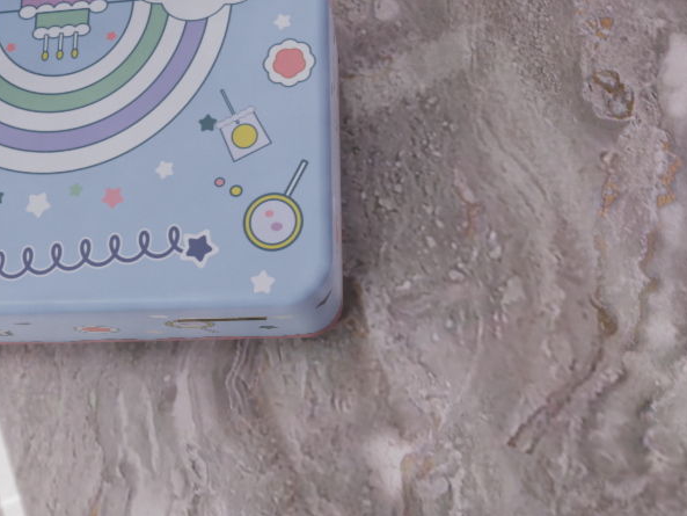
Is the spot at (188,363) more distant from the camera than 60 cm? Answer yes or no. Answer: No
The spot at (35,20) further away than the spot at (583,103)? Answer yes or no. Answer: No
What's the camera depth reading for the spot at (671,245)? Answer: ~29.6 cm
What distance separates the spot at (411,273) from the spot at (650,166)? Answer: ~9.5 cm
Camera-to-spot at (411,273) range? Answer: ~29.9 cm
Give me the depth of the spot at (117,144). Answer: ~23.8 cm
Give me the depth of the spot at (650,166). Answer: ~30.3 cm
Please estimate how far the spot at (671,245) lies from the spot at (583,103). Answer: ~6.2 cm
